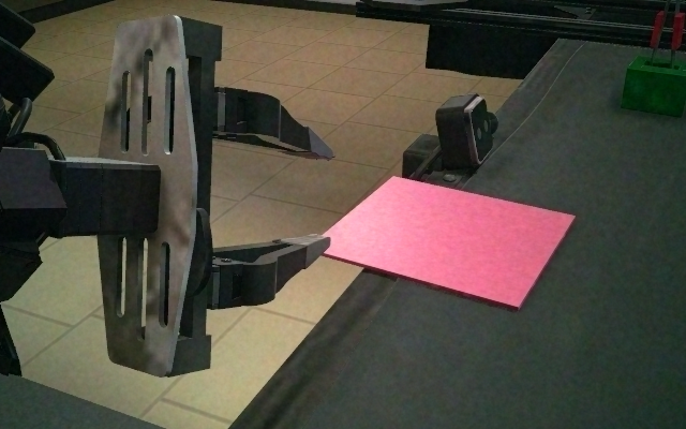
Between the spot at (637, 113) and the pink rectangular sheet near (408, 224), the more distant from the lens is the spot at (637, 113).
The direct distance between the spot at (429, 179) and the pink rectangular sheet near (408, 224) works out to 7.7cm.
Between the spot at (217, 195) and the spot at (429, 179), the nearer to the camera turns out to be the spot at (429, 179).
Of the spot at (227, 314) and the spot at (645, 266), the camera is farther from the spot at (227, 314).
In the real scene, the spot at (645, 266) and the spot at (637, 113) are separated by 27.6cm, point to point.
